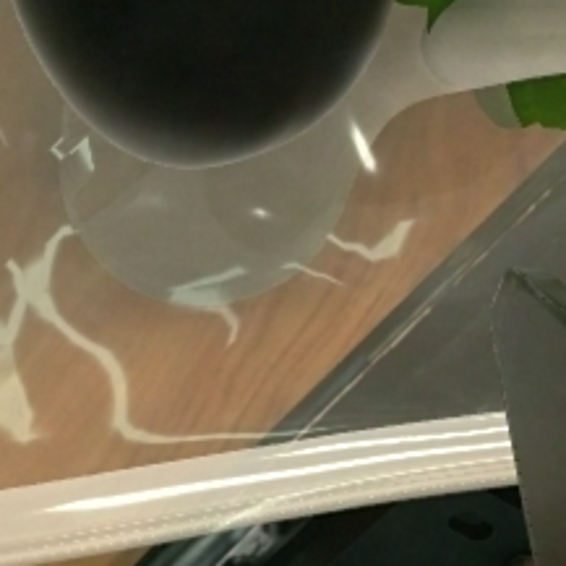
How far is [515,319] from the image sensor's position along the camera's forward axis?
0.465ft

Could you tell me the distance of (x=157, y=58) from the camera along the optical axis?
0.462 ft

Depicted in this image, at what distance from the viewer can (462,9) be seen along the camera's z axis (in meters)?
0.18

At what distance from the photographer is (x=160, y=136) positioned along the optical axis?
0.15 m

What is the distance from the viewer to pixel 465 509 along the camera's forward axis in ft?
0.81

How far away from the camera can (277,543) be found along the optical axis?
0.930ft

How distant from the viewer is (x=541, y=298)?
13.3cm
